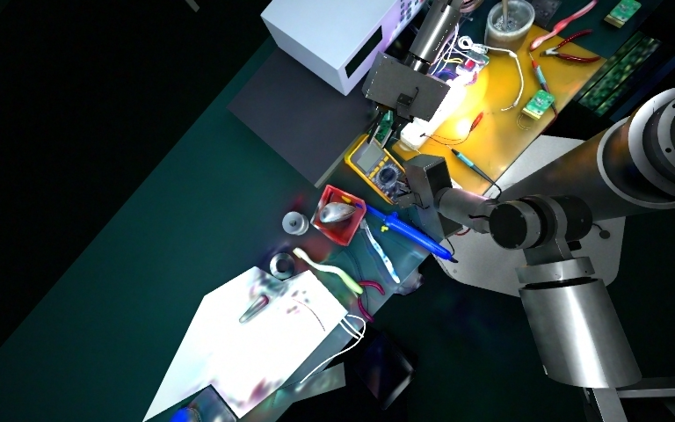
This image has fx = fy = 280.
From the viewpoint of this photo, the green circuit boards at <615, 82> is 95.5 cm away.
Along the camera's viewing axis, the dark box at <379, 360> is 125.6 cm out.
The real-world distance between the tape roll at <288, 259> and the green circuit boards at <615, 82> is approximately 123.4 cm.
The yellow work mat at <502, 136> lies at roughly 70.6 cm from the camera.
